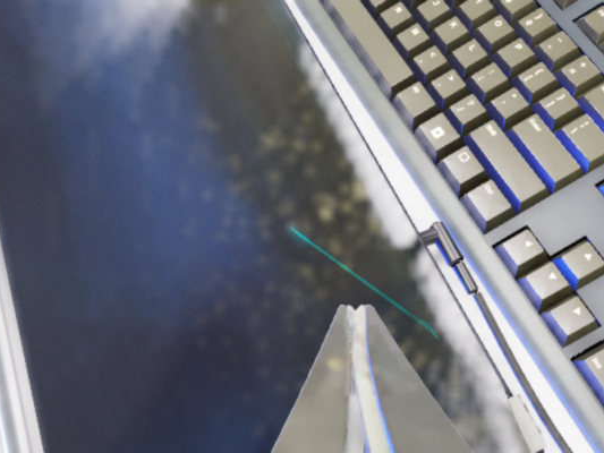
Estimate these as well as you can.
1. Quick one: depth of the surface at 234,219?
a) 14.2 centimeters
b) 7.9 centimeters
a)
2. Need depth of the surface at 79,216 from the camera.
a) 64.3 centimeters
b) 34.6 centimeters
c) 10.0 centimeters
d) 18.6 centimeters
c)
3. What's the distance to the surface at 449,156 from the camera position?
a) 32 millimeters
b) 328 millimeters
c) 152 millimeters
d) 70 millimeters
b)
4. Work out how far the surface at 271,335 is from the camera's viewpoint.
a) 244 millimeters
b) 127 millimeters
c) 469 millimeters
b)
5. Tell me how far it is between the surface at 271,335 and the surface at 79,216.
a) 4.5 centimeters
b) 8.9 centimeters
a)
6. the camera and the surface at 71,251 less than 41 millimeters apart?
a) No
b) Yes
a)
